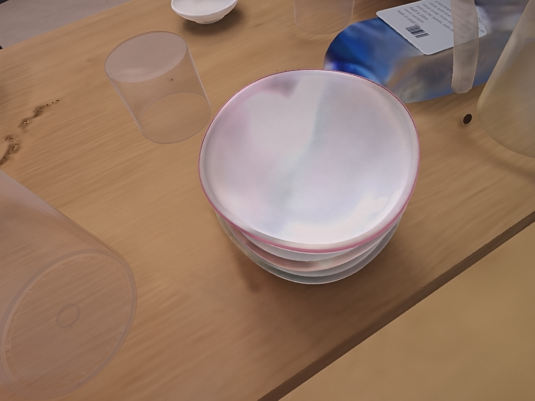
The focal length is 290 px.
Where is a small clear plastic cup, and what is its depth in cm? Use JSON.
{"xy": [163, 96], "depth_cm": 22.9}
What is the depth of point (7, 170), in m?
0.28
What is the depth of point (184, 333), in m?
0.18
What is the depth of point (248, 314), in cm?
18.3
